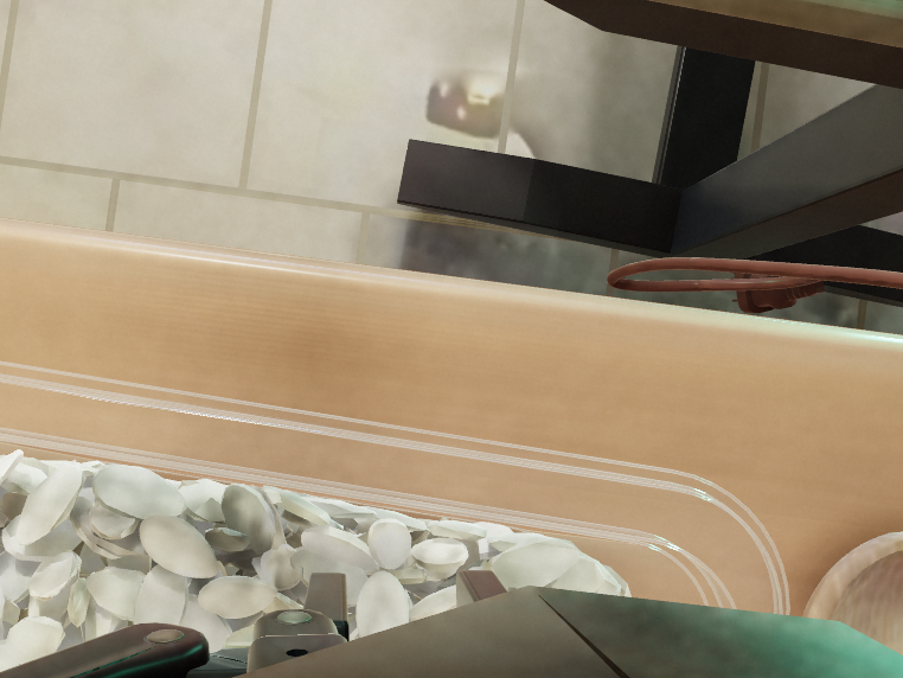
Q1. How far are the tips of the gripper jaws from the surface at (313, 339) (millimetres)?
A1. Approximately 80 mm.

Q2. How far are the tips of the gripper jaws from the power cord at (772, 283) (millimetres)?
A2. Approximately 343 mm.

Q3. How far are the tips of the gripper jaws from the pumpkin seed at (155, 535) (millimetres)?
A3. Approximately 51 mm.

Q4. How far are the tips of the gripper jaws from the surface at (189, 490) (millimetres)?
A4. Approximately 56 mm.

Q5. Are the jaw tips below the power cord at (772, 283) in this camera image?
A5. Yes.

